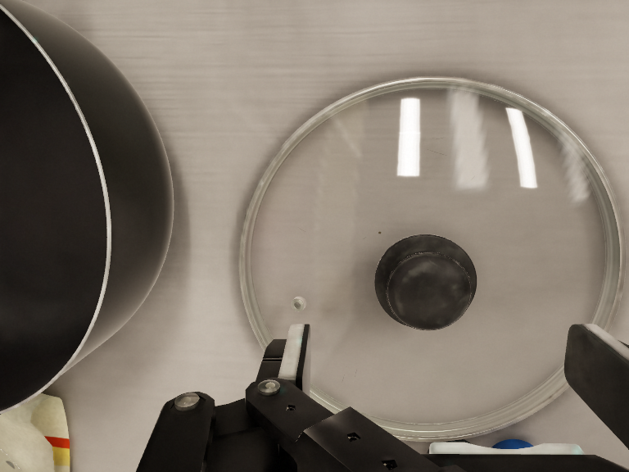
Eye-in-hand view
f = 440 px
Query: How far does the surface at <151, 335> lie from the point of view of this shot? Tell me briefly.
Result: 33.9cm.
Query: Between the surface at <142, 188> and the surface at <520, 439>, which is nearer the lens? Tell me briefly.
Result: The surface at <142, 188> is in front.
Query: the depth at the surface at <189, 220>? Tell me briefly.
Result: The depth is 31.6cm.
